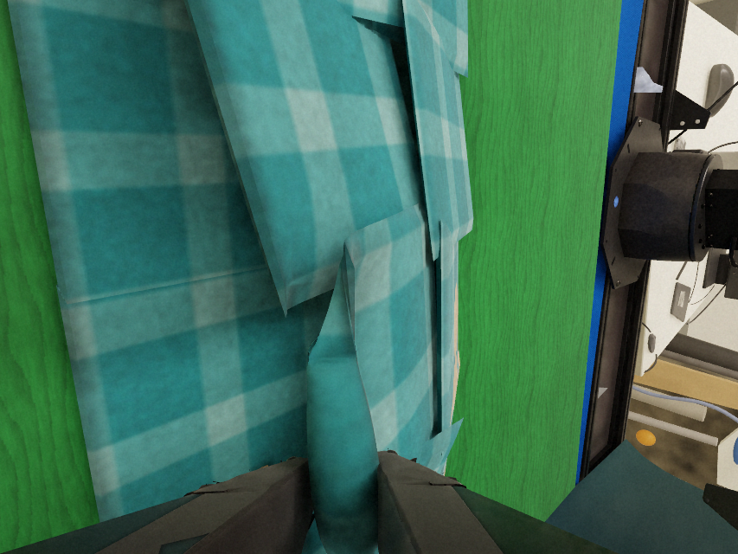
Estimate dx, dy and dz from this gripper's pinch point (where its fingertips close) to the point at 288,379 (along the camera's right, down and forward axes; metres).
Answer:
(-0.023, 0.000, 0.070)

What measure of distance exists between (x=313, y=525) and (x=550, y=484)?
325 mm

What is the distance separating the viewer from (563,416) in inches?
14.86

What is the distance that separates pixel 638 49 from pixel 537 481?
48.6cm

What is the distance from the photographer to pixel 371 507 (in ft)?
0.278

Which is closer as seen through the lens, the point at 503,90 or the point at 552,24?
the point at 503,90

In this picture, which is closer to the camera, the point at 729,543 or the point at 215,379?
the point at 215,379

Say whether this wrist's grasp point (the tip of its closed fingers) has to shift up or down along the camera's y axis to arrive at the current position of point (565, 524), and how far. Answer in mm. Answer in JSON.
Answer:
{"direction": "down", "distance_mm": 264}

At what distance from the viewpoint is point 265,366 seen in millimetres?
163

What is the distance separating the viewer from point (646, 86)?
53.9 centimetres

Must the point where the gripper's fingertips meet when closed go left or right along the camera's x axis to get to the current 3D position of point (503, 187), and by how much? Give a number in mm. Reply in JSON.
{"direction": "right", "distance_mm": 79}

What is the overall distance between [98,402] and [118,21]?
9.6 centimetres

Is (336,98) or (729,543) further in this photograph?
(729,543)

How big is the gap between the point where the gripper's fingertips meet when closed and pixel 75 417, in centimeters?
7.8

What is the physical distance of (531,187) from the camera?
0.923 feet

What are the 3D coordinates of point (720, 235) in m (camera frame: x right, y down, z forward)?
(0.400, -0.048, 0.535)

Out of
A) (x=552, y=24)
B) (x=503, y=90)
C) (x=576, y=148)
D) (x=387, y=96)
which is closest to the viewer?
(x=387, y=96)

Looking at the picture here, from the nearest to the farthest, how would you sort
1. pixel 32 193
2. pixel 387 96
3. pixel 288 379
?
1. pixel 32 193
2. pixel 387 96
3. pixel 288 379

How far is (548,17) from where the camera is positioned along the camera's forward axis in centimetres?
26.4

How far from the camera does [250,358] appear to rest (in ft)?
0.520

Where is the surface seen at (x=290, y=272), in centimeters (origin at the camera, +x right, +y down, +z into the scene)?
(-1.6, -0.1, 9.9)

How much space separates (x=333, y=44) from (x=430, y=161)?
0.045 m

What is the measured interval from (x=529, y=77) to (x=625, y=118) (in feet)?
1.209

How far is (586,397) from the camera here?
0.620m

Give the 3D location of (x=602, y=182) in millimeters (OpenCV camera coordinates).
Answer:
(176, -71, 356)

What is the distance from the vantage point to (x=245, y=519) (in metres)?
0.062

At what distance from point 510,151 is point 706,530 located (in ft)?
2.061
